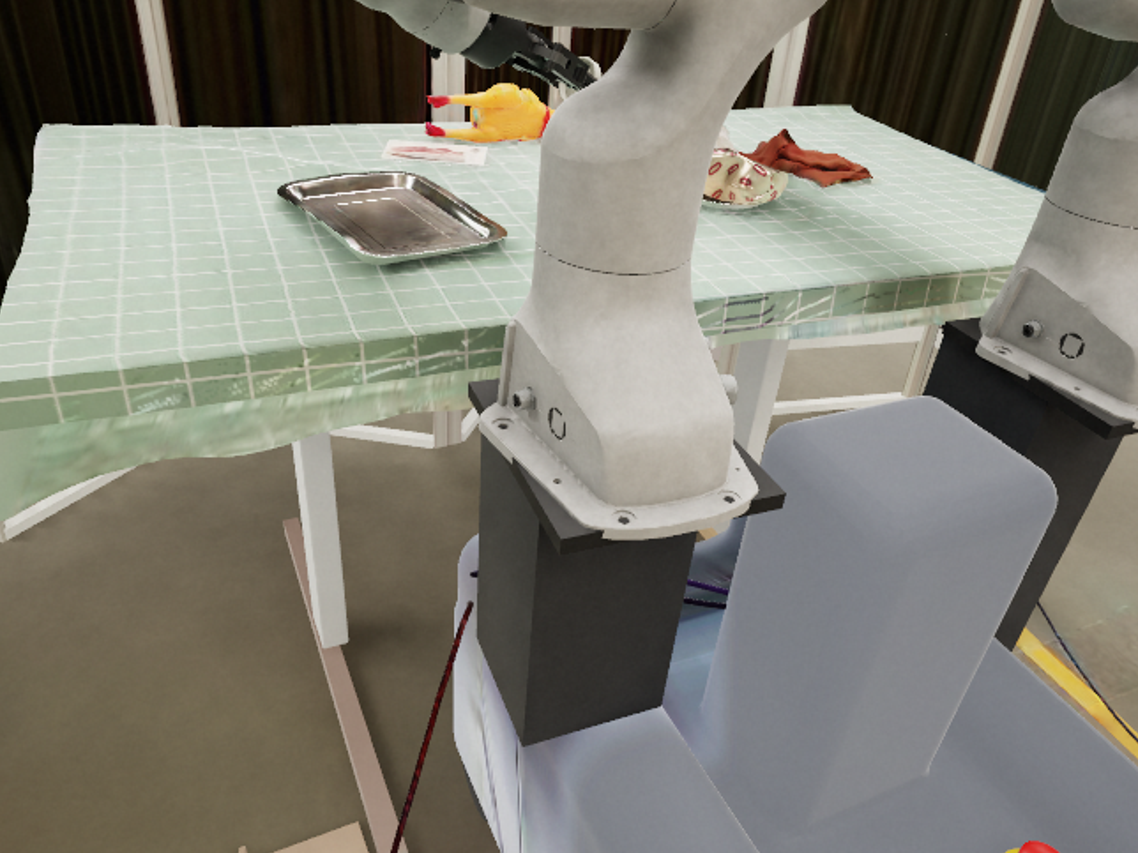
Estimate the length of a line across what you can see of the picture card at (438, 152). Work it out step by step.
Actual size ≈ 14.1 cm
Edge pixels: (385, 148), (485, 156)
Size in pixels = sqrt((485 - 385)^2 + (156 - 148)^2) = 100 px
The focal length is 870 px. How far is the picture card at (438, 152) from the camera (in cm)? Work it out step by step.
Distance = focal length * actual size / size in pixels = 870 * 14.1 / 100 = 122.7 cm
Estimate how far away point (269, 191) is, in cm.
105.4
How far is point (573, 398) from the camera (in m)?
0.575
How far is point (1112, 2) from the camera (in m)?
0.651
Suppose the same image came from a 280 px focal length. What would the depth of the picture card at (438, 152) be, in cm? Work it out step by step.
Distance = focal length * actual size / size in pixels = 280 * 14.1 / 100 = 39.5 cm
